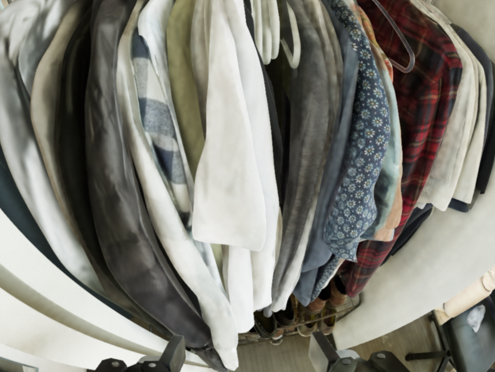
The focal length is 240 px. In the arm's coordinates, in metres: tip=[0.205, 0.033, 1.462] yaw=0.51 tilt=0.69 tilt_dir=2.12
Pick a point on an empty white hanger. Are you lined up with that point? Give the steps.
Empty white hanger: pixel (296, 39)
Going straight down, the gripper lands at: (242, 367)
Offset right in the picture ≈ 0.062 m
Offset up in the picture ≈ 0.234 m
Picture right, in the arm's axes = (cos(yaw), sin(yaw)) = (cos(0.51), sin(0.51)) = (0.873, 0.488)
Picture up, in the arm's axes = (-sin(yaw), cos(yaw)) = (-0.488, 0.873)
Move = offset right × picture right + offset up × picture up = 0.062 × (0.873, 0.488) + 0.234 × (-0.488, 0.873) = (-0.060, 0.235) m
Target = tip + move = (0.205, 0.033) + (-0.060, 0.235) = (0.145, 0.268) m
Length of the move = √((-0.060)² + 0.235²) = 0.243 m
Lined up (within 0.02 m)? 0.243 ≥ 0.02, so no
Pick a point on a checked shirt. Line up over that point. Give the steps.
Checked shirt: pixel (143, 74)
Going straight down, the gripper lands at: (242, 367)
Offset right in the picture ≈ -0.084 m
Offset up in the picture ≈ 0.167 m
Picture right, in the arm's axes = (cos(yaw), sin(yaw)) = (cos(0.51), sin(0.51)) = (0.873, 0.488)
Picture up, in the arm's axes = (-sin(yaw), cos(yaw)) = (-0.488, 0.873)
Move = offset right × picture right + offset up × picture up = -0.084 × (0.873, 0.488) + 0.167 × (-0.488, 0.873) = (-0.155, 0.105) m
Target = tip + move = (0.205, 0.033) + (-0.155, 0.105) = (0.050, 0.138) m
Length of the move = √((-0.155)² + 0.105²) = 0.187 m
Lined up before the move (within 0.02 m)? 0.187 ≥ 0.02, so no
